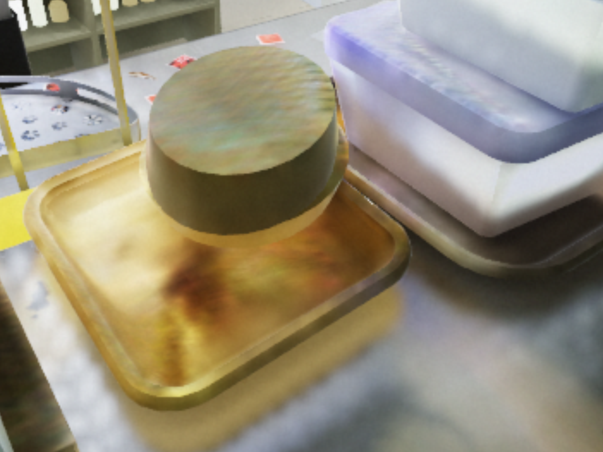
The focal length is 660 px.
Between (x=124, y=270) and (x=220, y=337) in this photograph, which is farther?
(x=124, y=270)

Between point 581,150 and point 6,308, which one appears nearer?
point 6,308

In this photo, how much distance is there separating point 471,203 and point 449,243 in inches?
1.20

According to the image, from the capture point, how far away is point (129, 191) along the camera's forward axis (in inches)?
16.04

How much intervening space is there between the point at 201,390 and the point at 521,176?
19.4 centimetres

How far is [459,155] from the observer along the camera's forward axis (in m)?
0.36

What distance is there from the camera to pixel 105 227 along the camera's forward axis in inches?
15.00

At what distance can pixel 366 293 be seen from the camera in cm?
32.4

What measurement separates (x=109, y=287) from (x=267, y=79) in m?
0.14

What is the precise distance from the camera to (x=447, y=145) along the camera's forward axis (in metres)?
0.37

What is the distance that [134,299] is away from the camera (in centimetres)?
33.7

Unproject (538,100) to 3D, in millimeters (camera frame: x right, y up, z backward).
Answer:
(119, 63, -346)

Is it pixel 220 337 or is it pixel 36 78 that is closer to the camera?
pixel 220 337

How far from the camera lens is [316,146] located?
0.32m

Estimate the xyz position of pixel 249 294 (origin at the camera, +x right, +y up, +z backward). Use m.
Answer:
(-0.027, -0.036, -0.343)

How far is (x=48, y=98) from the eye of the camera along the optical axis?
101.3 centimetres

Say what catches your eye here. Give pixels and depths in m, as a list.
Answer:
- lidded white box (483, 191): 0.360 m

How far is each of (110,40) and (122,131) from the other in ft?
0.42
